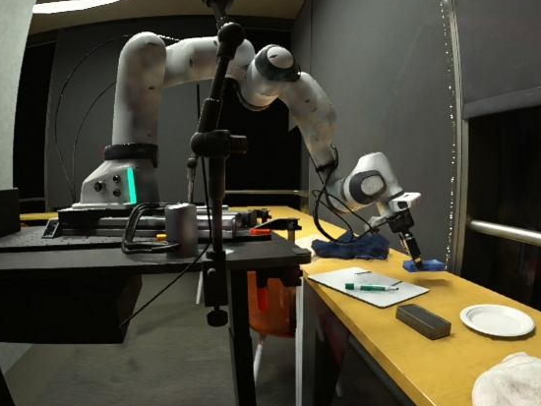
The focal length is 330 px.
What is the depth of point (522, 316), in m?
0.610
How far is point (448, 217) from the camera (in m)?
1.106
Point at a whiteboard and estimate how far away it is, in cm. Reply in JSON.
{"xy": [401, 294], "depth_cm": 80.8}
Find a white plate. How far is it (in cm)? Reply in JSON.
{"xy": [491, 317], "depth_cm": 64.8}
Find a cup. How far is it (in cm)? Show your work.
Position in the image: (178, 231)
Opposite edges: (180, 204), (183, 258)
Apparent size = sqrt((183 - 180)^2 + (258 - 204)^2) = 54 px
Actual size ≈ 8.5 cm
Depth = focal length * actual size / apparent size = 330 * 8.5 / 54 = 51.9 cm
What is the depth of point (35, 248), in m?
0.486
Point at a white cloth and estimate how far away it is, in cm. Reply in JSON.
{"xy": [514, 395], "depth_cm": 33.7}
